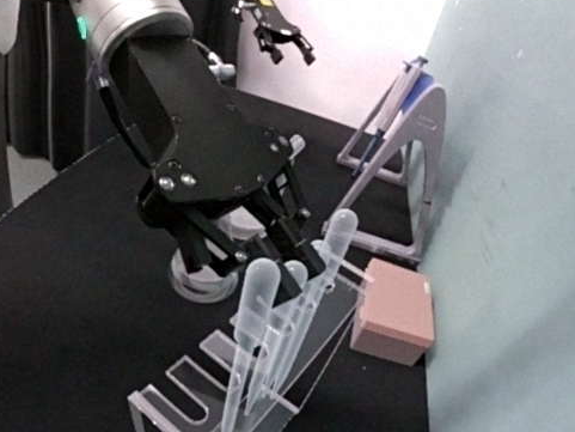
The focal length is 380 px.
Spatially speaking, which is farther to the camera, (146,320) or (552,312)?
(146,320)

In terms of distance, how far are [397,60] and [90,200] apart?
109.5cm

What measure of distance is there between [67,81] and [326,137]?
126.7cm

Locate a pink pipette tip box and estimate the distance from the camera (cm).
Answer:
(395, 314), 40.4 cm

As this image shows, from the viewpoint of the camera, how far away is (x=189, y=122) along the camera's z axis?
0.166 m

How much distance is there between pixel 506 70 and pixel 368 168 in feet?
0.797

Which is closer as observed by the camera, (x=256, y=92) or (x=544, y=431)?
(x=544, y=431)

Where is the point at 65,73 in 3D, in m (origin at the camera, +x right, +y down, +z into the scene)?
(-1.007, -0.616, 1.421)

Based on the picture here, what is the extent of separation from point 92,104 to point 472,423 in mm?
1676

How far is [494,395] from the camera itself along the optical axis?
257 millimetres

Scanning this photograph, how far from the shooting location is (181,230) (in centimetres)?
15.4

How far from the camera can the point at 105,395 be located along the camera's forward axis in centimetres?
30.0

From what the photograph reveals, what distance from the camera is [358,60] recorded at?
4.075 feet

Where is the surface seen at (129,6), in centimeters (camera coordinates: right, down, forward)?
(-8.1, -10.1, 15.8)

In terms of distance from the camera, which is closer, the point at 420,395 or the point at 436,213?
the point at 420,395

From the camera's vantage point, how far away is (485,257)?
0.361 metres

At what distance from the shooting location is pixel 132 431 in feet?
0.918

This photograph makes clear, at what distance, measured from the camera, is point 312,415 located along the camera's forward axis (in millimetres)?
338
